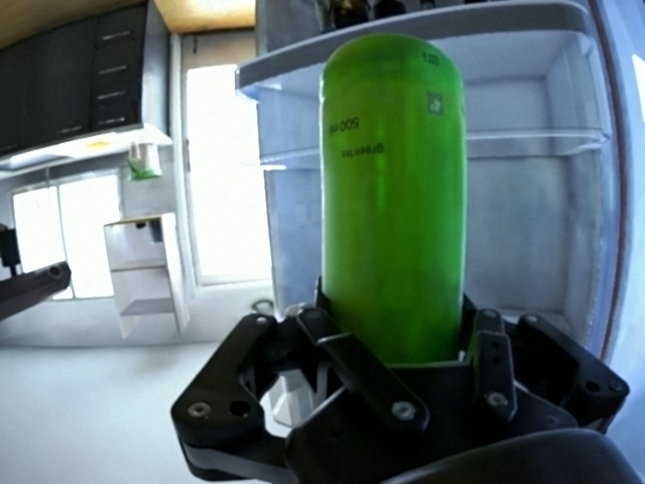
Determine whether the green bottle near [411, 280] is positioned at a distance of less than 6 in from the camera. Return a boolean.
True

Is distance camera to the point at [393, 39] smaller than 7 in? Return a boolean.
True

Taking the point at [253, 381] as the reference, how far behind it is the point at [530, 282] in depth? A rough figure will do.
10 in.

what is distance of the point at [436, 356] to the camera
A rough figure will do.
5 in.

